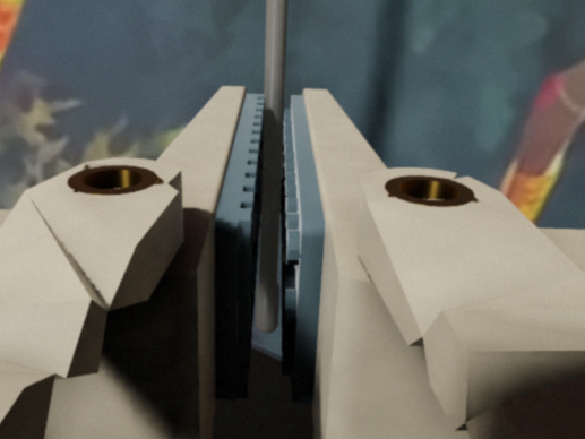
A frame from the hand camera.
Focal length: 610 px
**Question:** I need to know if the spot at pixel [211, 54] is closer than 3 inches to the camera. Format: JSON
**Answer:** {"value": false}

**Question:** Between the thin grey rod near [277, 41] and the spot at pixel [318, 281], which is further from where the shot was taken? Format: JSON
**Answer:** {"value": "thin grey rod near [277, 41]"}

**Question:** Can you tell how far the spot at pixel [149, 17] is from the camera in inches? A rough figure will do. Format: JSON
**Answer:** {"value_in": 5}

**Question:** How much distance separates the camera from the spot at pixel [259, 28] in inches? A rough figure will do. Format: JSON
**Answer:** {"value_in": 5}

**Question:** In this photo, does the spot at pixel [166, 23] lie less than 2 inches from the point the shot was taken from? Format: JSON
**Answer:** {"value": false}

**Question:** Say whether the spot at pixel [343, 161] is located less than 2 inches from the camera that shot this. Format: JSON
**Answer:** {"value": false}

